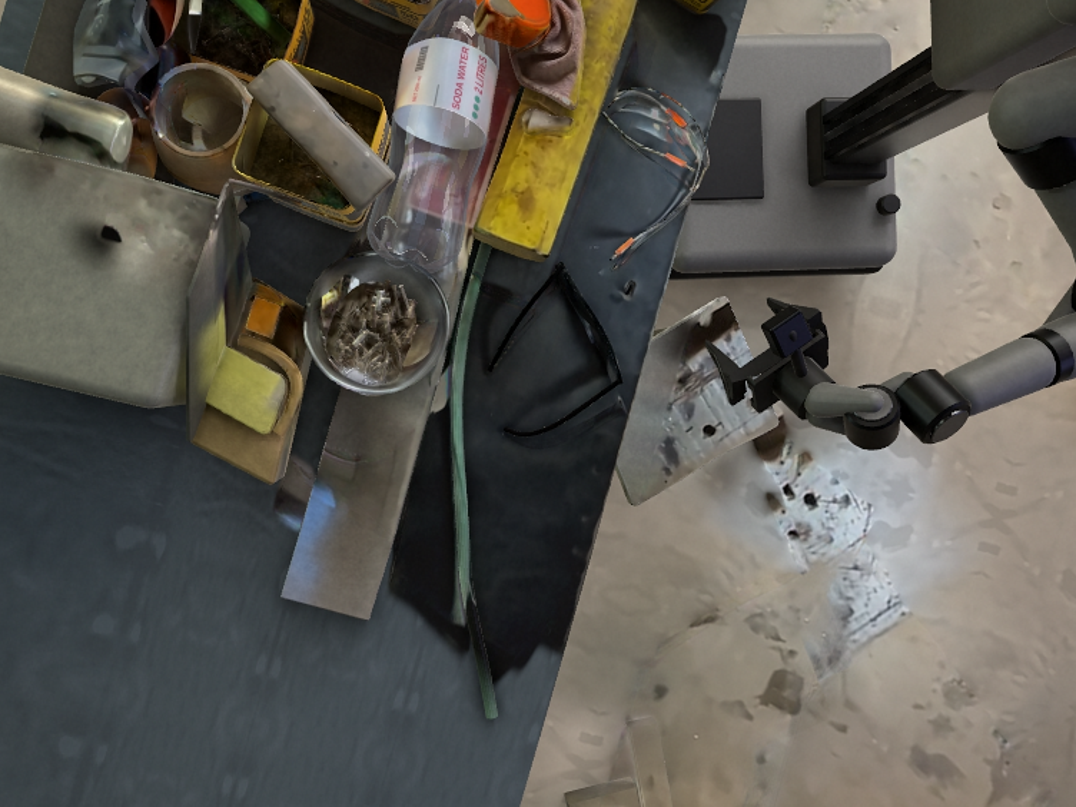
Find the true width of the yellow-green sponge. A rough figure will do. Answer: 8 cm
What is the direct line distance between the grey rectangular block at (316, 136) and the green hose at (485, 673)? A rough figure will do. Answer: 67 cm
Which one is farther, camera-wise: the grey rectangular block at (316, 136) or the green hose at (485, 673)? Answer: The green hose
